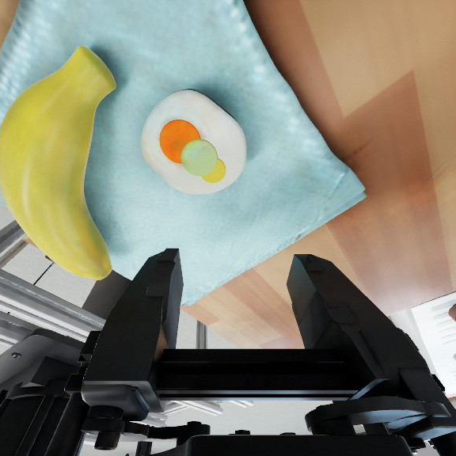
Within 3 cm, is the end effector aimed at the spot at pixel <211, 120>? Nope
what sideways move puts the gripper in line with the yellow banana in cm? Left: 6.7 cm
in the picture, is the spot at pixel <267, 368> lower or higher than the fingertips Lower
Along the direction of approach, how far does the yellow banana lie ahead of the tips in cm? Roughly 0.8 cm
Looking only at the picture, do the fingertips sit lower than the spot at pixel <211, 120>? Yep
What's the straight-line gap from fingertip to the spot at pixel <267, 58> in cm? Roughly 8.1 cm
